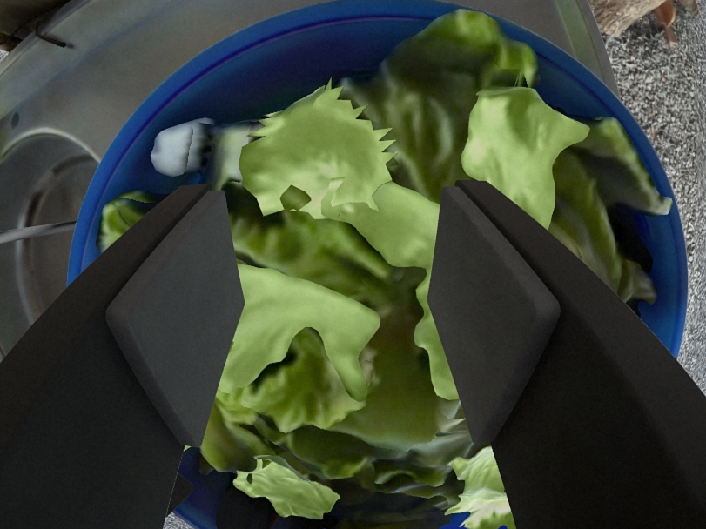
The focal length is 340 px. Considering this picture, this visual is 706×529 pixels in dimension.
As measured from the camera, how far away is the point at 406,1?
0.289 ft

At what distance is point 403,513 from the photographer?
180 millimetres

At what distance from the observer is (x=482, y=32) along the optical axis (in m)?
0.087

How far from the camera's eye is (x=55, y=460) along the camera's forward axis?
1.7cm

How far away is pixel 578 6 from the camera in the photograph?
173 millimetres

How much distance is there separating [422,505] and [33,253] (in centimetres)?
58.6

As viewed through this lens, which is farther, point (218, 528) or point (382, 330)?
point (218, 528)

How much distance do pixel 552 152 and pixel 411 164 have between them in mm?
50

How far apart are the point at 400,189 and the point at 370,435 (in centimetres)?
9.2

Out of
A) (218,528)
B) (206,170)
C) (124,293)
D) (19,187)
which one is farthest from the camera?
(19,187)

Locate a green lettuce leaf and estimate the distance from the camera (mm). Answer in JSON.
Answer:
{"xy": [258, 348], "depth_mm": 108}

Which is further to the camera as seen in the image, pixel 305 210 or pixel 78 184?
pixel 78 184

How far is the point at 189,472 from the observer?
164 mm

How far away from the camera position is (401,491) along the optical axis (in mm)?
147

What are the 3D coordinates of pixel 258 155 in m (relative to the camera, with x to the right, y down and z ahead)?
(-0.031, -0.035, 0.103)

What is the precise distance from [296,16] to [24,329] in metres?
0.583

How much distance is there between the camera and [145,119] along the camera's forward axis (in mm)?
98

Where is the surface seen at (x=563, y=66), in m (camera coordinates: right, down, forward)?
(0.076, -0.069, 0.090)
